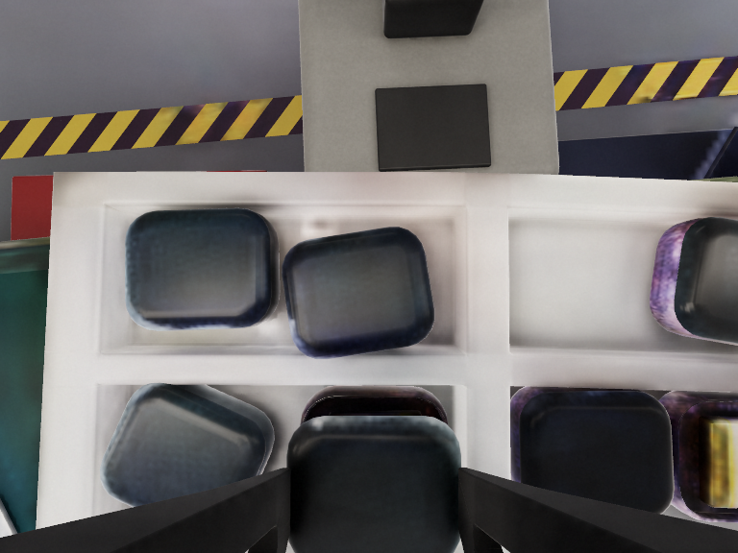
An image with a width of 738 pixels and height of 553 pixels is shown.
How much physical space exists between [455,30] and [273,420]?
70.7 cm

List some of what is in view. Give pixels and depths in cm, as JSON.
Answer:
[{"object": "purple casing", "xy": [658, 291], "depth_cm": 11.4}]

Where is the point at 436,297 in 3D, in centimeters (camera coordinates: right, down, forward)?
(2.4, 0.7, 11.9)

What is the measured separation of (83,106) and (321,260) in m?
1.05

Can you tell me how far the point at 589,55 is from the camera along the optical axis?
0.81 metres

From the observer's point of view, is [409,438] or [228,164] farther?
[228,164]

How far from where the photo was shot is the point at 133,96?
81.7 centimetres

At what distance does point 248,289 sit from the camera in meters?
0.10

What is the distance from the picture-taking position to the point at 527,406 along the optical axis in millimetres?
106

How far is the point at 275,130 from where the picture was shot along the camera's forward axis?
80.9cm

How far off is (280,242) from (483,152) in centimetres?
57.4

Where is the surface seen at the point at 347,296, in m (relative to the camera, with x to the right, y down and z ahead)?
(-0.007, 0.006, 0.105)

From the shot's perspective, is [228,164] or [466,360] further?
[228,164]

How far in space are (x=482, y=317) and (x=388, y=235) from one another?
39 millimetres

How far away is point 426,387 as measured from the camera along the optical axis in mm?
118

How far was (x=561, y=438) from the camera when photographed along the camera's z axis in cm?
10.3

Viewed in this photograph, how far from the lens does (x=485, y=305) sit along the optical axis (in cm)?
10.8

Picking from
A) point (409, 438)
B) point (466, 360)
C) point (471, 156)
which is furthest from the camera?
point (471, 156)
